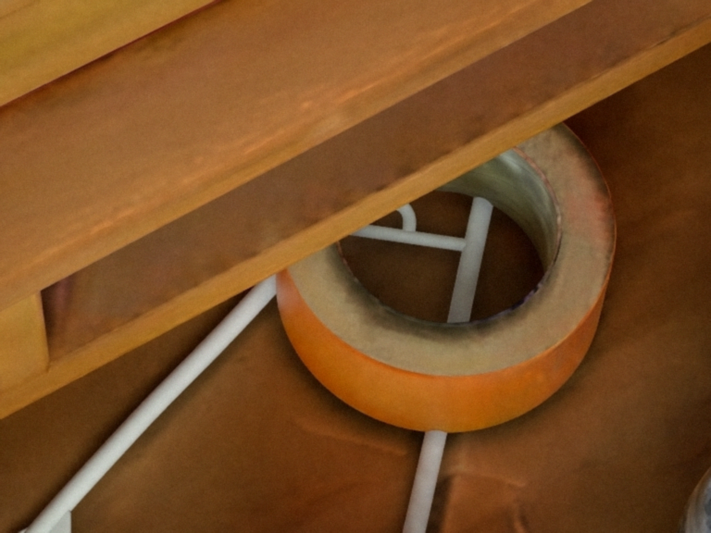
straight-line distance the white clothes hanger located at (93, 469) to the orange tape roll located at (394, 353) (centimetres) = 11.5
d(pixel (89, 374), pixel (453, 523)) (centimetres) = 14.0
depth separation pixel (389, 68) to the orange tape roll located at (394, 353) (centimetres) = 31.0
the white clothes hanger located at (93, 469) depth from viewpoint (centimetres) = 97.3
